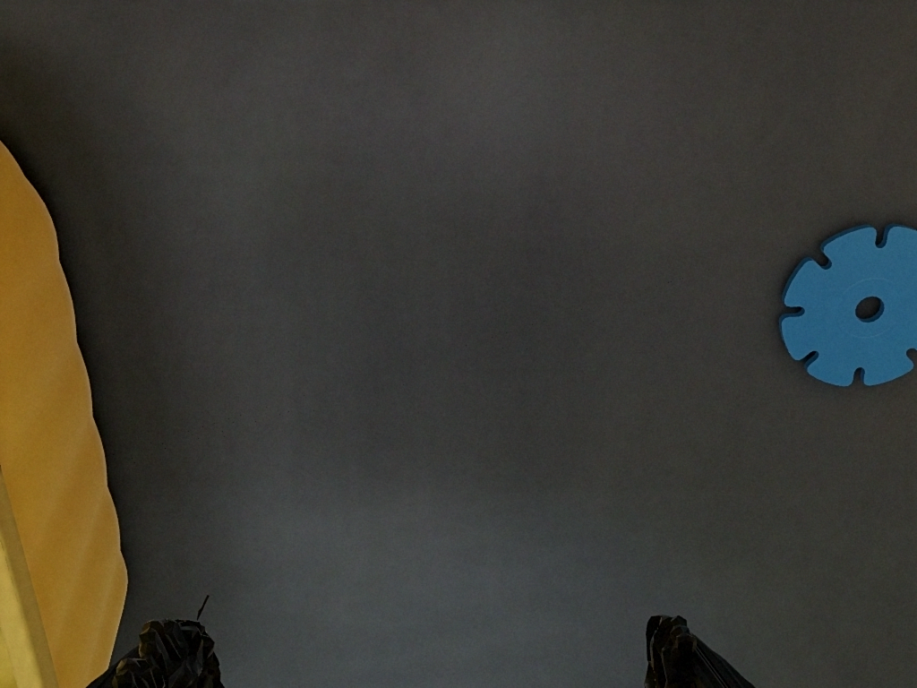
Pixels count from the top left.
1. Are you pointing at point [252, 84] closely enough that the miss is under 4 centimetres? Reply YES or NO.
NO
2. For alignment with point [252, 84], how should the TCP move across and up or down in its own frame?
3.2 centimetres to the left, 4.1 centimetres up
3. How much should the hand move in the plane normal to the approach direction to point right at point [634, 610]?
4.4 centimetres to the right, 7.6 centimetres down
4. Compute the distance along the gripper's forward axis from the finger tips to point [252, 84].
9.5 centimetres
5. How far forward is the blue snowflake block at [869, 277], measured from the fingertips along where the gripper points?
9.1 centimetres
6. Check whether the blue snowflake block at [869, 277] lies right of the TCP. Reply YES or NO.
YES
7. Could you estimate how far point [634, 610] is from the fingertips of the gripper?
12.7 centimetres
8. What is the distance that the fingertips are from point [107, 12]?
12.3 centimetres
